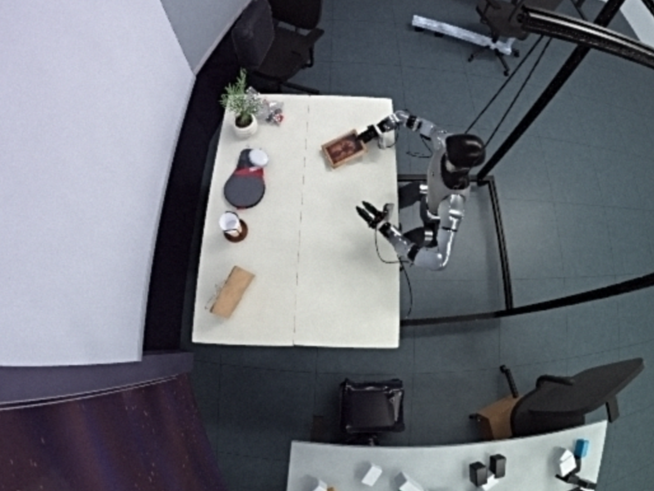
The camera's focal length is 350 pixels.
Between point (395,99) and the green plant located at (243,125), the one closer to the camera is the green plant located at (243,125).
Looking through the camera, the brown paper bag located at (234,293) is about 1.3 m away.
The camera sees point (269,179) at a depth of 1.5 m.
